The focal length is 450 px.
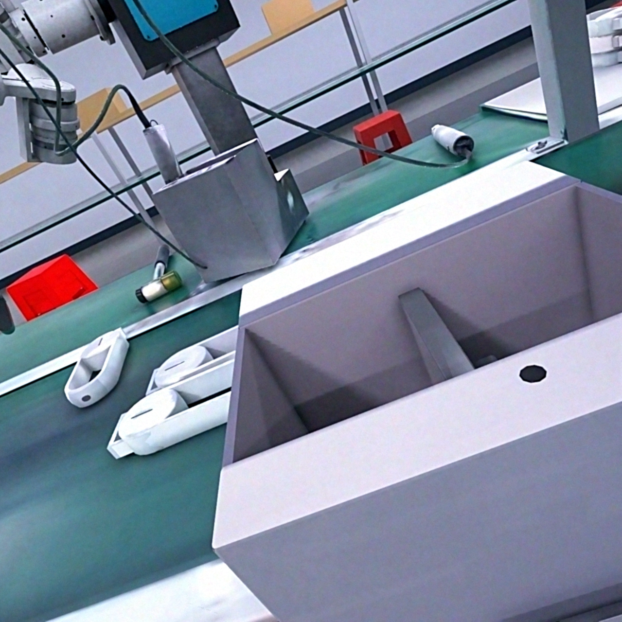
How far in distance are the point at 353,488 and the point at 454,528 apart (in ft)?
0.078

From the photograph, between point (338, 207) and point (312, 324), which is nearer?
point (312, 324)

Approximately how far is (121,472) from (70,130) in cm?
80.1

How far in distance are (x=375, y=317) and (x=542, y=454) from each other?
88 mm

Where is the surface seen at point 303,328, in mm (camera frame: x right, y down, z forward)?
(-3, 6, 163)

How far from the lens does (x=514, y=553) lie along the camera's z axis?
3.76 inches

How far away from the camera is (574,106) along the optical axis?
551 mm

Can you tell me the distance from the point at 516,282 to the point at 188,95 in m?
1.296

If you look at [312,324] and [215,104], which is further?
[215,104]

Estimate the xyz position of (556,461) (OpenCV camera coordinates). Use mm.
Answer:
(46, 28, 83)

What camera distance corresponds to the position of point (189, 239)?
0.651 m

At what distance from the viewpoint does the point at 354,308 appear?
0.161 metres

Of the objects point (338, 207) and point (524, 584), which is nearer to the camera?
point (524, 584)

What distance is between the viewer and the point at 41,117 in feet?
2.886

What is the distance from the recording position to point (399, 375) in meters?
0.178

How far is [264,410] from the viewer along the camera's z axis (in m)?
0.144

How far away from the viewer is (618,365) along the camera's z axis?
0.272 feet

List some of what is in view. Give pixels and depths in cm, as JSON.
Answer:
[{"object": "metal upright post", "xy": [570, 79], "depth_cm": 53.6}, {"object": "dark screwdriver cord", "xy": [170, 46], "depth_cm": 50.5}]
